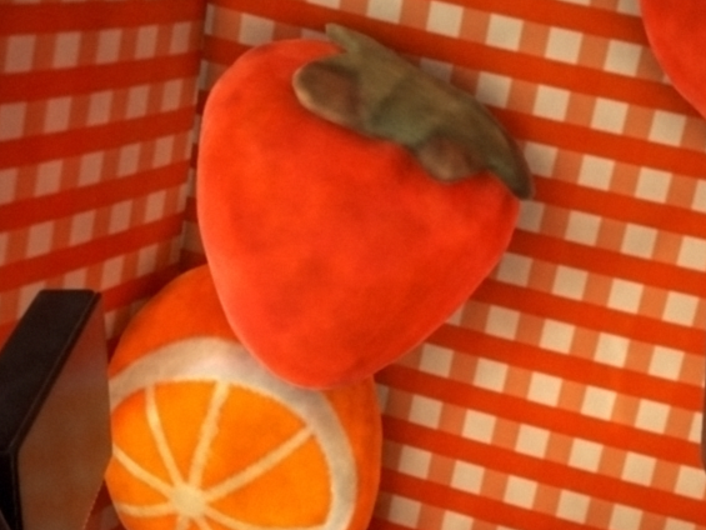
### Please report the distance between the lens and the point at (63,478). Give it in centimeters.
The point at (63,478) sits about 13.4 cm away.

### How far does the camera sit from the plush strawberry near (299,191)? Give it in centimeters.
It's 18.8 cm away.

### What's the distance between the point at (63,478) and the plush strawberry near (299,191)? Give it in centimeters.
Around 6.5 cm, point to point.

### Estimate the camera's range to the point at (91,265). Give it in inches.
Its depth is about 9.3 in.

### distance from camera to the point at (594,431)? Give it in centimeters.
The depth is 24.8 cm.

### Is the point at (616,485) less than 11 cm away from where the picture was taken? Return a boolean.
False

